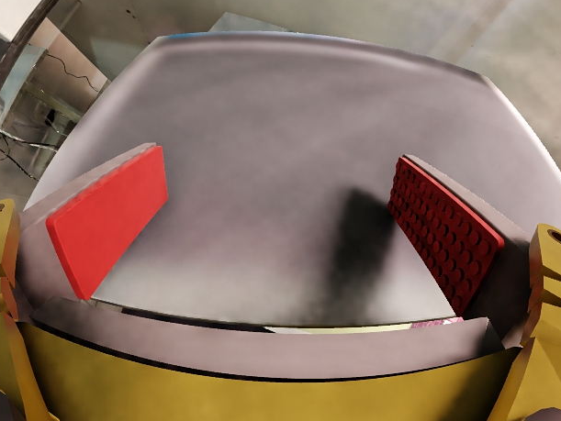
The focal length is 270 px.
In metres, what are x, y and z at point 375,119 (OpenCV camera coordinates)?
(0.052, -0.050, 0.135)

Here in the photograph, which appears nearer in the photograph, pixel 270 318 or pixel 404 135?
pixel 270 318

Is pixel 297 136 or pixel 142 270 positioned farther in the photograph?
pixel 297 136

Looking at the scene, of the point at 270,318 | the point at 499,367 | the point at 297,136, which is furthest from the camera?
the point at 297,136

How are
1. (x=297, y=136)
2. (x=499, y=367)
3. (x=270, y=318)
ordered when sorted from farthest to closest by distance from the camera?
(x=297, y=136) → (x=270, y=318) → (x=499, y=367)

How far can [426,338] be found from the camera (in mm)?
22

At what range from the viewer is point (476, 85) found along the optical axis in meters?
0.19

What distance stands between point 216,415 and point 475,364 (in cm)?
2.3

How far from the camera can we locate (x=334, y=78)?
0.523 feet

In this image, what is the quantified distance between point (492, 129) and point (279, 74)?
6.31 inches

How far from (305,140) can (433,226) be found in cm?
7.4

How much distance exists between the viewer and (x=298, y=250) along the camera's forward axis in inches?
3.52

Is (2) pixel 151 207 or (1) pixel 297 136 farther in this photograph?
(1) pixel 297 136

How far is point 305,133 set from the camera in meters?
0.12

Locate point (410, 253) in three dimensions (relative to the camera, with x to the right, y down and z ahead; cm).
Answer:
(4.8, 1.6, 9.0)

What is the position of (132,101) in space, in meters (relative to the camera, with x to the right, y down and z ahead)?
(-0.091, -0.067, 0.138)

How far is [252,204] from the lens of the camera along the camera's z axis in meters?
0.10

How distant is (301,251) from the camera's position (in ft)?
0.29

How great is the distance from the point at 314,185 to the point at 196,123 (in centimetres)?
6.8

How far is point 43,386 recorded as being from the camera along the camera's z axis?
0.042 ft

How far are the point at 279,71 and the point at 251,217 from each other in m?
0.12

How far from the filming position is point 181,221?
3.68 inches

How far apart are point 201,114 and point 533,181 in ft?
0.70
